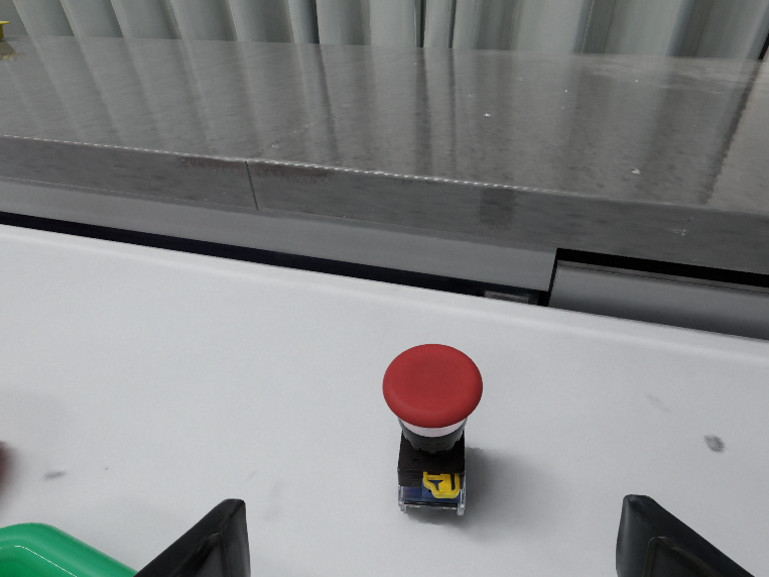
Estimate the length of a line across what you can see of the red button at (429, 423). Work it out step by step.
Physical size ≈ 7.1 cm
Opposite edges: (425, 509), (434, 344)
Size in pixels = √((434 − 425)² + (509 − 344)²) = 165 px
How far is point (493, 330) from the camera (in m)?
0.28
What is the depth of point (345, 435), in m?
0.22
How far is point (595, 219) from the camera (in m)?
0.25
